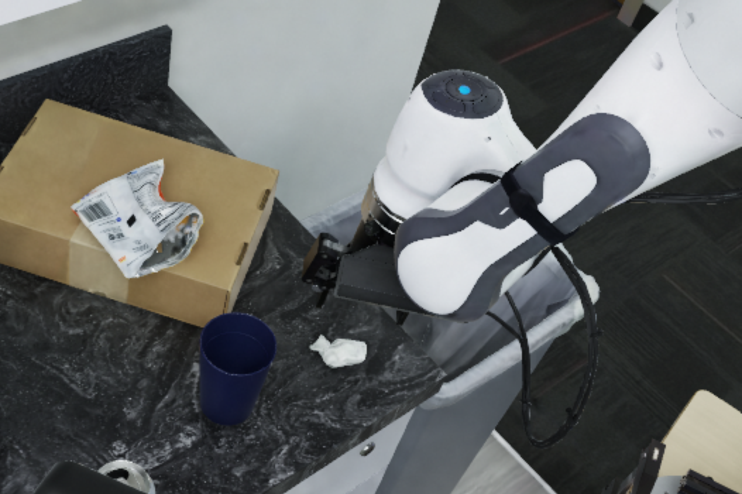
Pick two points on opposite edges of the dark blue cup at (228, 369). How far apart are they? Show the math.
Physical size ≈ 7.7 cm
Edges: (199, 369), (269, 369)
Size in pixels = 269 - 199 = 70 px
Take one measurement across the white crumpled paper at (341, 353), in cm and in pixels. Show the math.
Physical size ≈ 6.5 cm
Edges: (312, 349), (365, 357)
Size in pixels = √((365 - 312)² + (357 - 349)²) = 54 px
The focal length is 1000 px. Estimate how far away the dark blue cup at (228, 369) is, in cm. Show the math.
Distance = focal length × physical size / size in pixels = 1000 × 7.7 / 70 = 110.0 cm
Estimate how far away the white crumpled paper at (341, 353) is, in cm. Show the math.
Distance = focal length × physical size / size in pixels = 1000 × 6.5 / 54 = 120.4 cm
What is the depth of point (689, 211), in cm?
277.4
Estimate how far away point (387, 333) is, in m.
1.24
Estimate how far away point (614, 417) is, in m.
2.29
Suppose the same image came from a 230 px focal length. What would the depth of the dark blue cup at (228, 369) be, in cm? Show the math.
Distance = focal length × physical size / size in pixels = 230 × 7.7 / 70 = 25.3 cm
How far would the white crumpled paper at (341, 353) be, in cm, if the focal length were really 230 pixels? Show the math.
Distance = focal length × physical size / size in pixels = 230 × 6.5 / 54 = 27.7 cm
